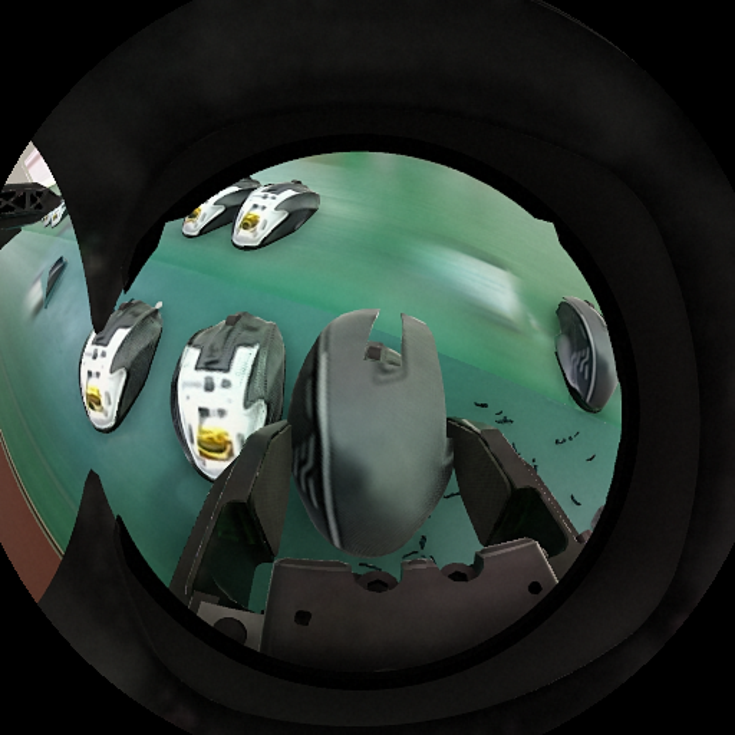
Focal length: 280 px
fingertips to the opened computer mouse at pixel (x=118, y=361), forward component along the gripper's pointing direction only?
5.6 centimetres.
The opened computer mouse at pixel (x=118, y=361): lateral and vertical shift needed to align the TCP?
Left by 18.3 centimetres / up by 1.2 centimetres.
